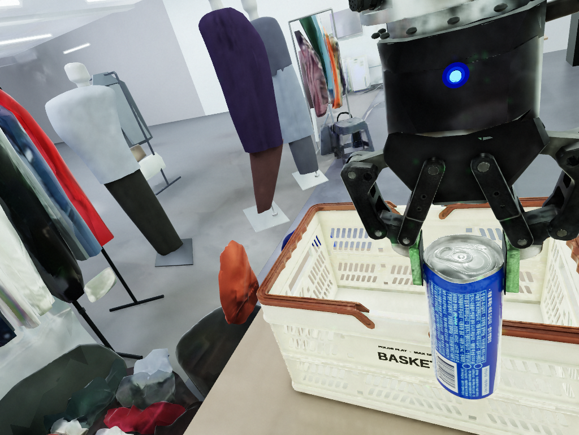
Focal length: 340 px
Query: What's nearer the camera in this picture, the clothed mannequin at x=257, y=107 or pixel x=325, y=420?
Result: Pixel x=325, y=420.
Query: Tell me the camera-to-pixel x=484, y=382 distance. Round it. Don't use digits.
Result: Eleven inches.
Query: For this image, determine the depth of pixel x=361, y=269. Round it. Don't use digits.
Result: Thirty-one inches.
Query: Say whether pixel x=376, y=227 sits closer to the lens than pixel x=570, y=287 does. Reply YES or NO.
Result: YES.
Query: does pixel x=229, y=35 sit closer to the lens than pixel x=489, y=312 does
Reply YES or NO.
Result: NO.
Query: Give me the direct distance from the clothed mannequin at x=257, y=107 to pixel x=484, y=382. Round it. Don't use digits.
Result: Seventy-eight inches.
